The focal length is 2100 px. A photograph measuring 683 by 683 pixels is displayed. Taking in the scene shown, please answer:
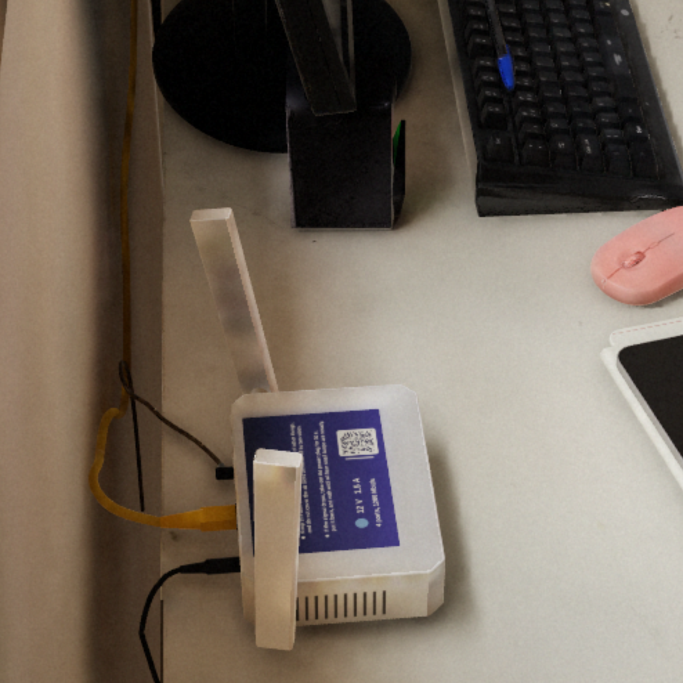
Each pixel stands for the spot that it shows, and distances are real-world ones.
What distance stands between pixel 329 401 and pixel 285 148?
0.305 m

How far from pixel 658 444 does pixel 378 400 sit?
16.8cm

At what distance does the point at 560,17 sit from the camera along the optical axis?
5.051 ft

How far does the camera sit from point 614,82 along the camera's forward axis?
1486 millimetres

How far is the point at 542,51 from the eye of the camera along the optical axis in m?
1.497

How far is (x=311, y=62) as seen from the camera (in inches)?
51.49

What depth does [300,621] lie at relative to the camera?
1.134m

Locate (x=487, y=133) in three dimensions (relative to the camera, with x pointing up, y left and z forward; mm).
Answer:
(142, -99, 1426)

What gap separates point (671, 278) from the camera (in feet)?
4.404

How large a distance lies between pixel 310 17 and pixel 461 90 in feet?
0.708

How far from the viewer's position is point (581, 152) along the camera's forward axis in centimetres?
141.3

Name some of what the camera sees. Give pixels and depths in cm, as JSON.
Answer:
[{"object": "black keyboard", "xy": [581, 11], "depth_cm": 155.1}, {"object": "black speaker", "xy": [358, 166], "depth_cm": 137.4}, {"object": "white router", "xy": [329, 524], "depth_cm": 114.5}]

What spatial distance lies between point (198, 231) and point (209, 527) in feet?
0.539

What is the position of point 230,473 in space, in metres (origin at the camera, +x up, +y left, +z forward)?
(-0.076, 0.064, 1.215)

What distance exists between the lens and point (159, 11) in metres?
2.077
